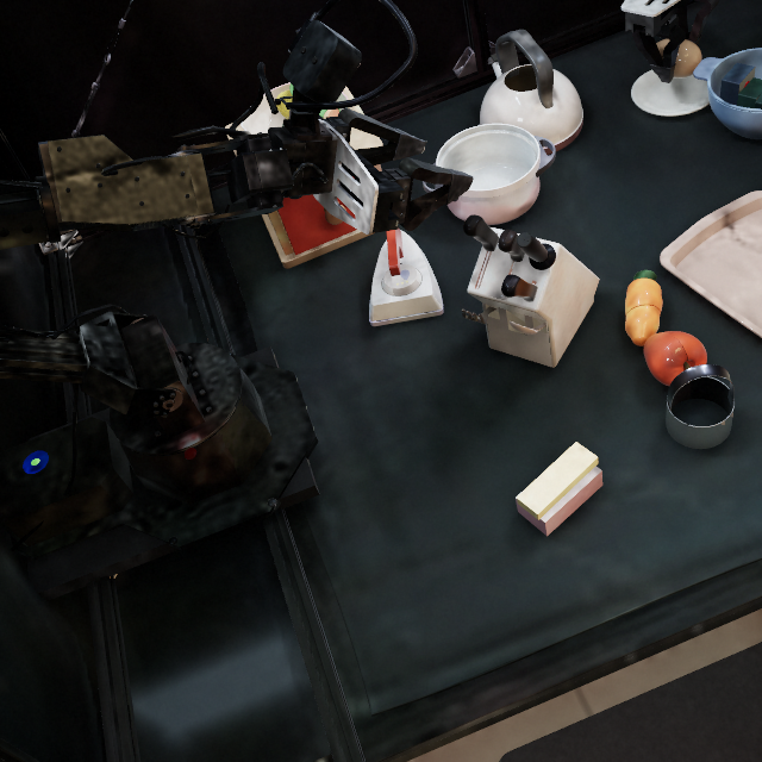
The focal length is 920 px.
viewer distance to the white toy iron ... 94.9 centimetres
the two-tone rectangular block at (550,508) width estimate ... 4.5 centimetres
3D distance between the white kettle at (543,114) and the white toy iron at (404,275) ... 27.0 centimetres
